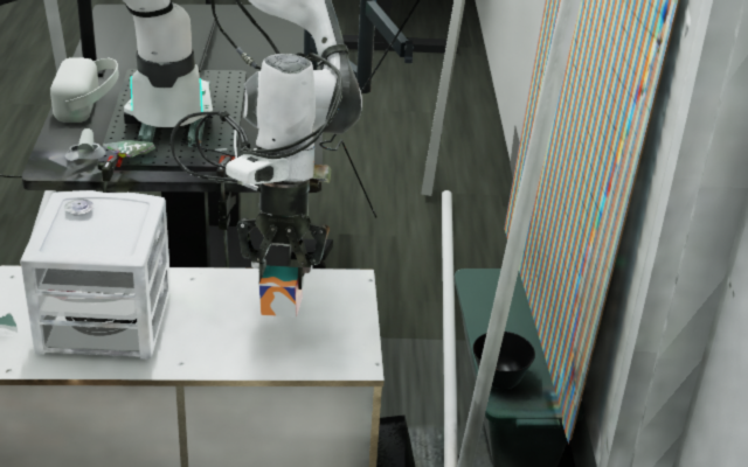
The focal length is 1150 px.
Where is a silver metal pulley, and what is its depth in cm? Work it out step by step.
Position in the image: (77, 206)
Opposite edges: (64, 207), (93, 207)
Size in the image = 93 - 64 = 29 px
Physical size ≈ 4.3 cm
Depth = focal length × physical size / size in the image = 1150 × 4.3 / 29 = 170.5 cm
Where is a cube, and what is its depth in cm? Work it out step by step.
Position in the image: (284, 280)
Opposite edges: (279, 316), (282, 266)
Size in the image = √((282 - 279)² + (316 - 266)²) = 50 px
Physical size ≈ 7.8 cm
Depth = focal length × physical size / size in the image = 1150 × 7.8 / 50 = 179.4 cm
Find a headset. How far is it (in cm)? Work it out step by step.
Position in the image: (73, 95)
Opposite edges: (50, 90), (109, 90)
Size in the image = 109 - 50 = 59 px
Physical size ≈ 12.3 cm
Depth = focal length × physical size / size in the image = 1150 × 12.3 / 59 = 239.7 cm
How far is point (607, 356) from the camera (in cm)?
252.1
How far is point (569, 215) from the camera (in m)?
2.659
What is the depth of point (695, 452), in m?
2.262
